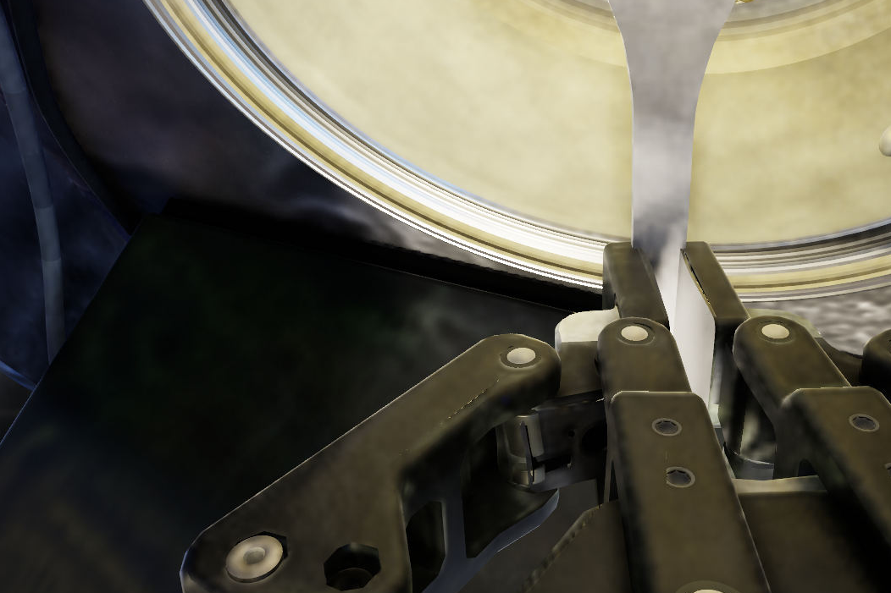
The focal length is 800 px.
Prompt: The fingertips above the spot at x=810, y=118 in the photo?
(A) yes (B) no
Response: B

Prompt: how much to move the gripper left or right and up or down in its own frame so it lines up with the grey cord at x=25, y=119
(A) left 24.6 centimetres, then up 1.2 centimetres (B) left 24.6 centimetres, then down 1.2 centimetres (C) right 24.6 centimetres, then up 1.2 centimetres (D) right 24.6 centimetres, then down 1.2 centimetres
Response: B

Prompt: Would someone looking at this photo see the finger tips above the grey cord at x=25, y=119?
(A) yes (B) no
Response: B

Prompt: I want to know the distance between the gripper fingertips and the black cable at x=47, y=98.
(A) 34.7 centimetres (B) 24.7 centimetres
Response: A

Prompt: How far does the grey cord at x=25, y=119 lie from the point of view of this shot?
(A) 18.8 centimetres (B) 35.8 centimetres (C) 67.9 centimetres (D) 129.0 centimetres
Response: B

